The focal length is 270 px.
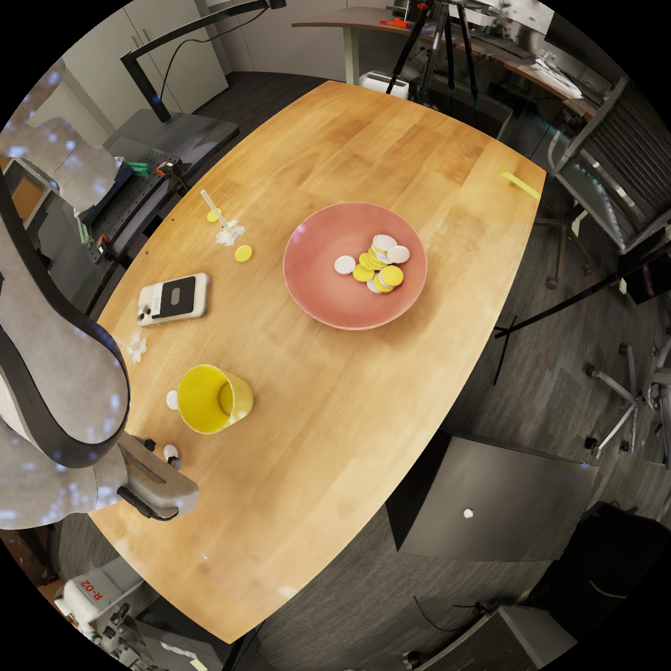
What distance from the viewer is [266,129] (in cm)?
45.7

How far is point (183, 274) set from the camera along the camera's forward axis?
39.2 centimetres

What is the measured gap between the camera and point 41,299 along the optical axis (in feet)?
0.28

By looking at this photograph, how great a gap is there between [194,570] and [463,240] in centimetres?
69.8

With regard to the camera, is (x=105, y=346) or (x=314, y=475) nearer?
(x=105, y=346)

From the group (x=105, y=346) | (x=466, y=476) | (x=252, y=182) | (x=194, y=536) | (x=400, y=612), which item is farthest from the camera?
(x=400, y=612)

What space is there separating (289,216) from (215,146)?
308 mm

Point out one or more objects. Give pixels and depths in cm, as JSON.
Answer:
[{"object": "red bowl", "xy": [327, 286], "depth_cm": 36.2}, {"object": "smartphone", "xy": [166, 306], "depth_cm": 36.5}, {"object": "yellow cup", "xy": [210, 391], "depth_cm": 32.5}]

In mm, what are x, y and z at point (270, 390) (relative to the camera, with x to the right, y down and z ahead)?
(-85, 72, 342)

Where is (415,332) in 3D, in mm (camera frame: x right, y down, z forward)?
(104, -4, 344)

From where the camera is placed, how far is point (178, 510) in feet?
0.69

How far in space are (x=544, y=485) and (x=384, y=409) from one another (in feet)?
1.96

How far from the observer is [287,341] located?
35.4 centimetres

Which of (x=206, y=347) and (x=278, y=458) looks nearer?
(x=278, y=458)

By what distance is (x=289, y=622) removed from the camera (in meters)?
0.82

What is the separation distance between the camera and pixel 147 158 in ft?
1.50

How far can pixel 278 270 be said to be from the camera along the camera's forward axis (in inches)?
14.85

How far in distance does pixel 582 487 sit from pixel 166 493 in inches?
38.21
